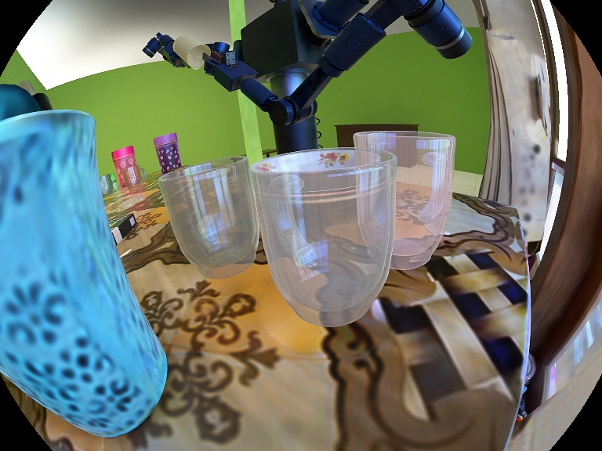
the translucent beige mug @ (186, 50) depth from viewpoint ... 0.459 meters
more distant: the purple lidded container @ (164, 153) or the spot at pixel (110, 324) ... the purple lidded container @ (164, 153)
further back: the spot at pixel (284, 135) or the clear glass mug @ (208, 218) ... the spot at pixel (284, 135)
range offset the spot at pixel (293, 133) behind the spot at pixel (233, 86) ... 0.258 meters
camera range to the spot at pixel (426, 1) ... 0.187 meters
